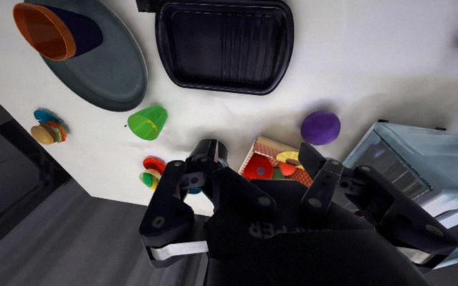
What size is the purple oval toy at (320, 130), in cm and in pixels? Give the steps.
True size ≈ 7.5 cm
Opposite edges: (320, 111), (320, 145)
Size in the image = 145 − 111 = 34 px
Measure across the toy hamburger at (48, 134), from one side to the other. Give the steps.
True size ≈ 6.7 cm
Opposite edges: (46, 123), (51, 143)
Size in the image = √((51 − 46)² + (143 − 123)²) = 21 px
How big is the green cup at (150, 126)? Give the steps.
True size ≈ 7.6 cm
Opposite edges: (142, 109), (156, 137)
Size in the image = √((156 − 142)² + (137 − 109)²) = 31 px
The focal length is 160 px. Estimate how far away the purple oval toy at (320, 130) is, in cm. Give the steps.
Distance from the camera = focal length × true size ÷ size in the image = 160 × 7.5 ÷ 34 = 35.3 cm
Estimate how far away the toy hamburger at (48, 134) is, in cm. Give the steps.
Distance from the camera = focal length × true size ÷ size in the image = 160 × 6.7 ÷ 21 = 51.0 cm
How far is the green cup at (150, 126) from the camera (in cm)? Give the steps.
Distance from the camera = focal length × true size ÷ size in the image = 160 × 7.6 ÷ 31 = 39.2 cm
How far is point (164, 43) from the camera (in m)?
0.309
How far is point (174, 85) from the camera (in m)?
0.385
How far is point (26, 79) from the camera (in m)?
0.446
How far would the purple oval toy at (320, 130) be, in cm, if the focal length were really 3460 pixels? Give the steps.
Distance from the camera = focal length × true size ÷ size in the image = 3460 × 7.5 ÷ 34 = 763.2 cm
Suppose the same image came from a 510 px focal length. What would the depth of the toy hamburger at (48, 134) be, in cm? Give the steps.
Distance from the camera = focal length × true size ÷ size in the image = 510 × 6.7 ÷ 21 = 162.7 cm
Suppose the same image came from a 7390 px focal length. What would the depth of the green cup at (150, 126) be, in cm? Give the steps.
Distance from the camera = focal length × true size ÷ size in the image = 7390 × 7.6 ÷ 31 = 1811.7 cm
